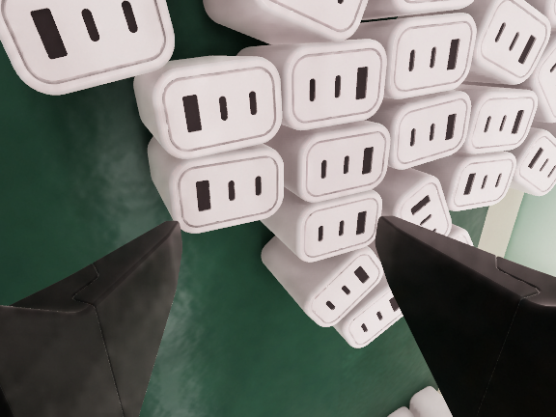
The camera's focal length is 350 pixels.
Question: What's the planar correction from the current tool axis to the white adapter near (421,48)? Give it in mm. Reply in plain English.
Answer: 57 millimeters right and 52 millimeters up, roughly.

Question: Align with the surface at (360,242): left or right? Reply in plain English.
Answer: I'd say right.

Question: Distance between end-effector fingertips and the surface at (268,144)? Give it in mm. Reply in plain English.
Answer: approx 60 millimeters

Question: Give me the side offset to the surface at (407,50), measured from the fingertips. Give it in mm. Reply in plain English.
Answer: My estimate is 51 millimeters right.

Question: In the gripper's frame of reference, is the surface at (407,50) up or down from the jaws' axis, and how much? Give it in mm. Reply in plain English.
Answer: Approximately 52 millimeters up.

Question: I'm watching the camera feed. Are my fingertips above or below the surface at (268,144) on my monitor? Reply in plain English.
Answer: In the picture, the fingertips are below the surface at (268,144).

